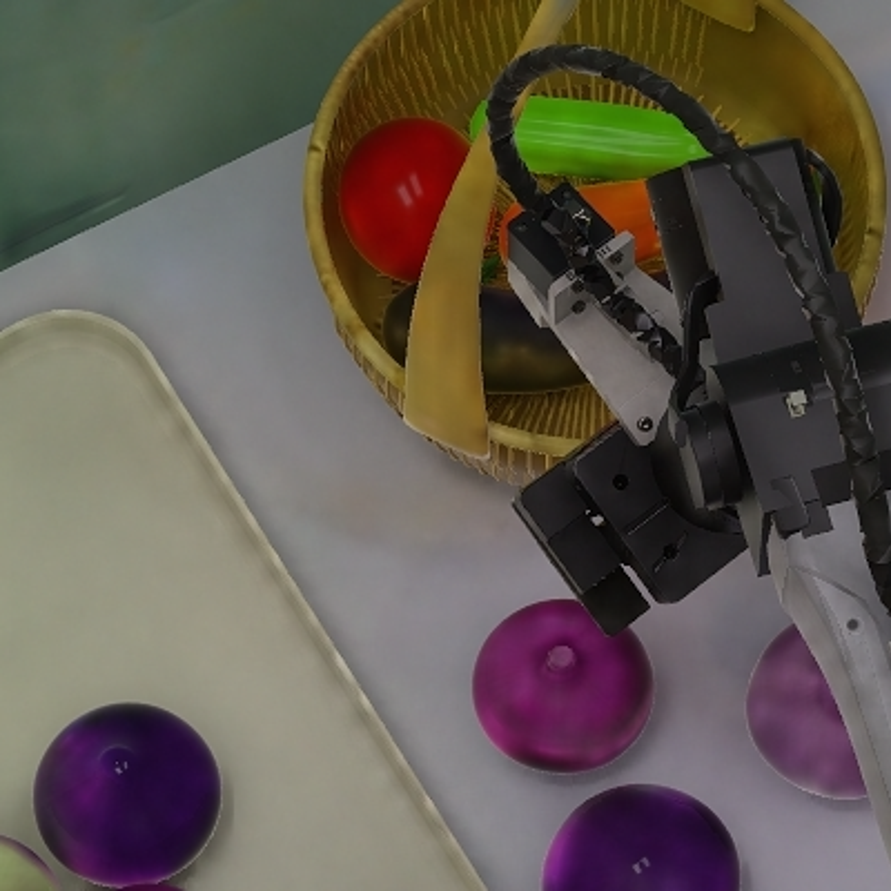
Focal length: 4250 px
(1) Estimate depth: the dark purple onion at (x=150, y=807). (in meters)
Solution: 1.73 meters.
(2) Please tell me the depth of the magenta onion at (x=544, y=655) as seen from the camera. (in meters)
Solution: 1.76 meters.
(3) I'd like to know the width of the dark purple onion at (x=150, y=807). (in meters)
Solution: 0.08 meters.
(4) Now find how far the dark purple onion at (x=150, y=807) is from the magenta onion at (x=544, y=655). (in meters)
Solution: 0.17 meters.
